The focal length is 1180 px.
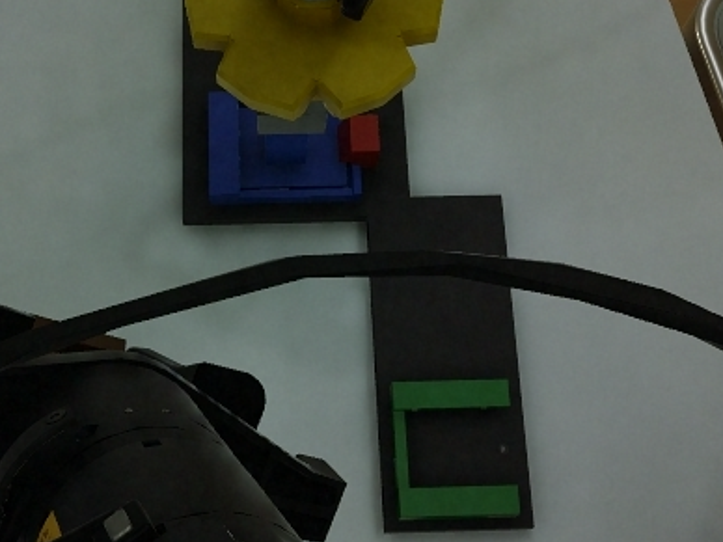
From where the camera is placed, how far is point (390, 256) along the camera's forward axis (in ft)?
0.704

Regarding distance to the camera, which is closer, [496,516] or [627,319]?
[496,516]

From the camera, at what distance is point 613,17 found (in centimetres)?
64.4

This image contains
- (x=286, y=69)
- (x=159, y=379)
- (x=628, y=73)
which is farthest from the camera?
(x=628, y=73)

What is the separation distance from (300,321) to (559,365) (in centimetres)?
12.7

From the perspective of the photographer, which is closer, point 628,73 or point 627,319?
point 627,319

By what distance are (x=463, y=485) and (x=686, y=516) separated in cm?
10.6

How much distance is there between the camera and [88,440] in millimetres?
266

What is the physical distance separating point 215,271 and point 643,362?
214 mm

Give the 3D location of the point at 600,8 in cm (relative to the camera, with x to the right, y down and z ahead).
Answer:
(12.9, -14.2, 64.5)

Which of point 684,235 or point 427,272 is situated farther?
point 684,235

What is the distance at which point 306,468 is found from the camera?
0.340 metres

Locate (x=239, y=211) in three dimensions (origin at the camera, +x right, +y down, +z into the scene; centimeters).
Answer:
(-6.1, -3.0, 58.3)

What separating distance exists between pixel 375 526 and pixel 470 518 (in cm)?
4.4

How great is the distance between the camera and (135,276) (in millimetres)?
577

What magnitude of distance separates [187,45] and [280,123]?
0.161 metres

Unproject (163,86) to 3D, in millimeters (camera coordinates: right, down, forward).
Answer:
(-104, -97, 611)

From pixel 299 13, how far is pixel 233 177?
19.6 cm

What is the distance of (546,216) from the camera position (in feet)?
1.979

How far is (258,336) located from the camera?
22.51 inches

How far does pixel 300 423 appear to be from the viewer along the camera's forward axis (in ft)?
1.836

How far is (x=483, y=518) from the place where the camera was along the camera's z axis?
0.543m

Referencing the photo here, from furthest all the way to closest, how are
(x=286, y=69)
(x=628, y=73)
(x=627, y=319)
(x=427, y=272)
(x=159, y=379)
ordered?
(x=628, y=73)
(x=627, y=319)
(x=286, y=69)
(x=159, y=379)
(x=427, y=272)
